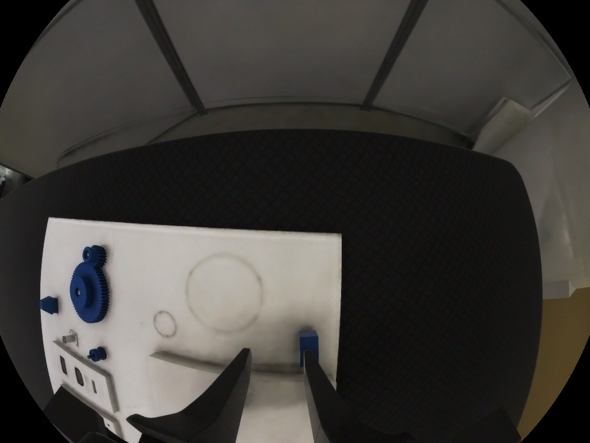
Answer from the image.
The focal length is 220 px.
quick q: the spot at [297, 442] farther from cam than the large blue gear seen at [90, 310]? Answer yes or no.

no

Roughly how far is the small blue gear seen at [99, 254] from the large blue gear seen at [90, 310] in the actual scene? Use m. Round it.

roughly 0.06 m

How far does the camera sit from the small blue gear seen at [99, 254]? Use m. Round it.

roughly 0.15 m

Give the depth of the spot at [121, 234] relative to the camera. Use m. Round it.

roughly 0.16 m

